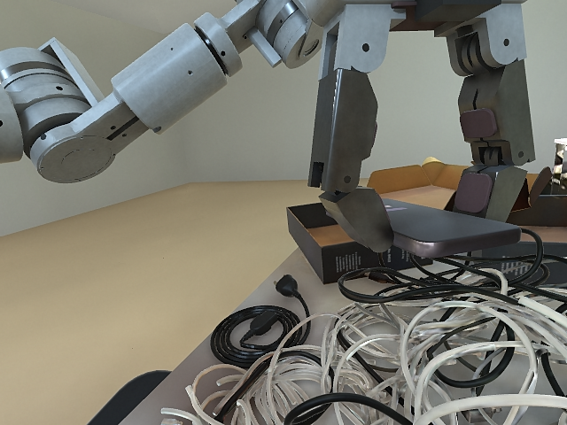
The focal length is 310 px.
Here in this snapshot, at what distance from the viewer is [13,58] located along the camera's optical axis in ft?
1.389

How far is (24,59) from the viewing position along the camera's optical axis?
427mm

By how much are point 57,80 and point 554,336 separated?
644 millimetres

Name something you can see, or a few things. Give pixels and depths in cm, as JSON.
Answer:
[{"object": "black smartphone", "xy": [410, 234], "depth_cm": 21.2}, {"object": "black power cable", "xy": [247, 359], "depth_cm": 41.5}]

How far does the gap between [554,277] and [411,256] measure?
0.829 ft

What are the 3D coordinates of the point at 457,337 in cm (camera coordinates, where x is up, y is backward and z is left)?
(-13.1, -32.5, -18.2)

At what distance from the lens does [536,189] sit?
0.628 m

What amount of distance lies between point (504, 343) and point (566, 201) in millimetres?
680

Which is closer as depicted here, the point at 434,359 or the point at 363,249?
the point at 434,359

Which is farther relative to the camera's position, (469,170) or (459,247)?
(469,170)

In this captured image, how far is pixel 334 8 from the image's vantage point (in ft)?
0.622

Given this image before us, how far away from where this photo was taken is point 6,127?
0.376m

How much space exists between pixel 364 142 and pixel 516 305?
0.224m

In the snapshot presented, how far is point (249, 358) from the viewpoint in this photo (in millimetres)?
420

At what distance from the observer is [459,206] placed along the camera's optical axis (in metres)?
0.261

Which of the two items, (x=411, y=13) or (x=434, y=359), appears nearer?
(x=411, y=13)

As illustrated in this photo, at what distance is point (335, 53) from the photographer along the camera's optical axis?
0.655 ft

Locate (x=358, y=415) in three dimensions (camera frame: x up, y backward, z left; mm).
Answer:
(-212, -323, -78)
